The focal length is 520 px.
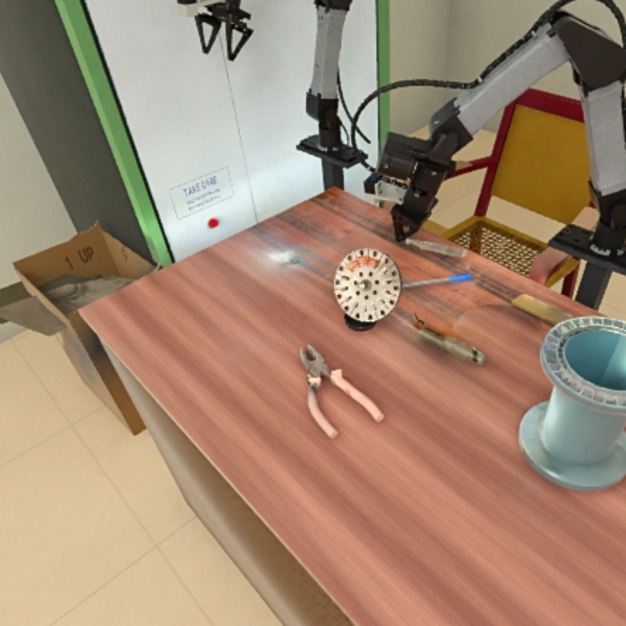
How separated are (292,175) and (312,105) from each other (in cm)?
34.6

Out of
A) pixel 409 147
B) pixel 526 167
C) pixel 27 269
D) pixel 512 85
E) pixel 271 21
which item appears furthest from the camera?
pixel 27 269

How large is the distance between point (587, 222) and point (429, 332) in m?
0.702

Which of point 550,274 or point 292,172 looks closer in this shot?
point 550,274

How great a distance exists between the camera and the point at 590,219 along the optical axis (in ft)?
4.317

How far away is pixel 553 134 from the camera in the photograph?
1.490 m

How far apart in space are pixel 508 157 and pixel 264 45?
781mm

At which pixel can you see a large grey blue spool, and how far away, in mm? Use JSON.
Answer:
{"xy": [559, 449], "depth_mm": 665}

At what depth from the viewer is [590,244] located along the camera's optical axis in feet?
3.402

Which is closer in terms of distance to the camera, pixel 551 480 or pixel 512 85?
pixel 551 480

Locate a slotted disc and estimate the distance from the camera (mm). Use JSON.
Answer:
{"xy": [365, 286], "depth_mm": 913}

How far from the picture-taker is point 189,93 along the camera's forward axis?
1414 mm

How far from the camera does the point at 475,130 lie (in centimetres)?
89.6

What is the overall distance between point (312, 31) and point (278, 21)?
12.5 centimetres

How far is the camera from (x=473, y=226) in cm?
170.4

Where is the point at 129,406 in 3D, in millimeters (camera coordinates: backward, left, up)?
(-1704, 588, -307)

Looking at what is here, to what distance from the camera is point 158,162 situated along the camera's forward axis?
1.435 meters

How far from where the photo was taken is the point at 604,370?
2.171 ft

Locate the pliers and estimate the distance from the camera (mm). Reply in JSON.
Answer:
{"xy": [313, 382], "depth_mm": 830}

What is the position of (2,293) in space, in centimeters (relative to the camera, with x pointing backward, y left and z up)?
(-173.4, 97.5, 5.2)
